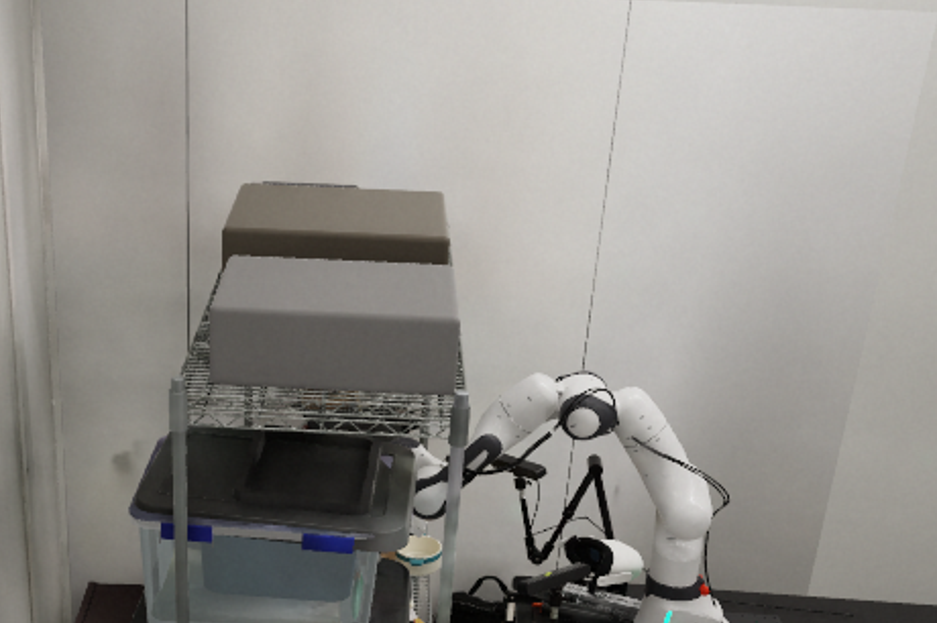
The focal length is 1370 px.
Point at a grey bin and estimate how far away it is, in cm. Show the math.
Pixel: (394, 334)
Endpoints: (210, 319), (460, 330)
Span in pixels = sqrt((460 - 210)^2 + (330 - 319)^2) = 250 px
True span ≈ 44.6 cm
Distance from the camera = focal length * true span / span in pixels = 1370 * 44.6 / 250 = 244.4 cm
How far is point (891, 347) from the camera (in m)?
3.88
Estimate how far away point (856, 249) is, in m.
3.76
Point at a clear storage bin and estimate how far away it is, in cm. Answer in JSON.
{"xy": [269, 599], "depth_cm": 270.5}
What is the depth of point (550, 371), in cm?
392.6
